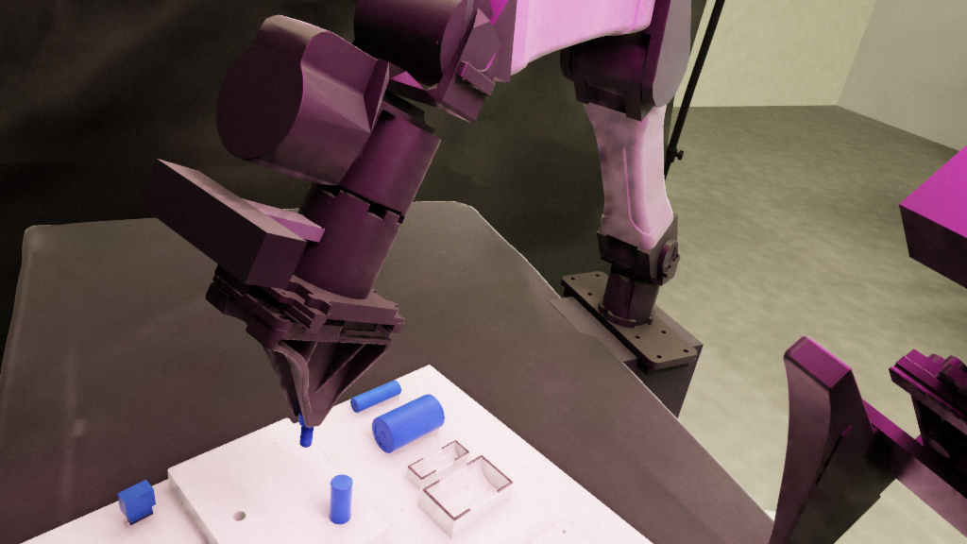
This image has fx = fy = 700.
Input: Need the large blue cylinder at x=423, y=409's length. In millimeters, please. Just the number.
Output: 65
Input: Tell me if the large blue cylinder at x=423, y=409 would slide into a 70 millimetres opening without touching the sides.
Output: Yes
Input: Identify the one closer to the camera: the large blue cylinder at x=423, y=409 or the blue cylinder peg at x=336, y=508.
Output: blue cylinder peg
